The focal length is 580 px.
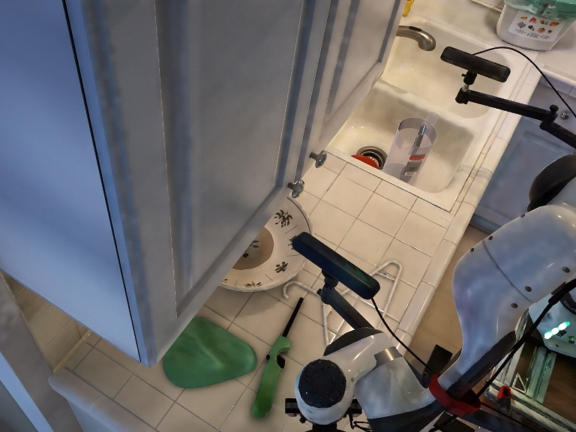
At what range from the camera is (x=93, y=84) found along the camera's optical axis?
385mm

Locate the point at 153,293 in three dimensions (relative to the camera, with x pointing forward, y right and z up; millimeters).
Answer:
(646, -150, -87)

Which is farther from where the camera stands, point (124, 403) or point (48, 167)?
point (124, 403)

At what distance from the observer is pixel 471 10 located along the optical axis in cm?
225.3

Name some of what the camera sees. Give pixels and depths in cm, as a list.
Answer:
- clear container (404, 156): 182.4 cm
- cabinet door (183, 139): 53.3 cm
- green utility lighter (274, 373): 127.7 cm

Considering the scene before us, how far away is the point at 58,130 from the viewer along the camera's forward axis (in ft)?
1.483

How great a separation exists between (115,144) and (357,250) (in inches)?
44.93

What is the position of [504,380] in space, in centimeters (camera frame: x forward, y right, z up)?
(127.7, 46.5, -35.4)

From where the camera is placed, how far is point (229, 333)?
1.334m

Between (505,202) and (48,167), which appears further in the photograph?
(505,202)

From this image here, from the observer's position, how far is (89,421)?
1374 mm

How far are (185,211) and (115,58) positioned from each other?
0.859 feet

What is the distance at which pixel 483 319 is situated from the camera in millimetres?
806

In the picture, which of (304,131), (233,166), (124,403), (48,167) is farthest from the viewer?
(124,403)

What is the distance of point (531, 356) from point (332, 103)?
2.637ft

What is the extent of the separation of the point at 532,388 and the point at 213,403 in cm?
68.4

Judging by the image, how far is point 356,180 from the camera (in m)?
1.669

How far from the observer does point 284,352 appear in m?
1.332
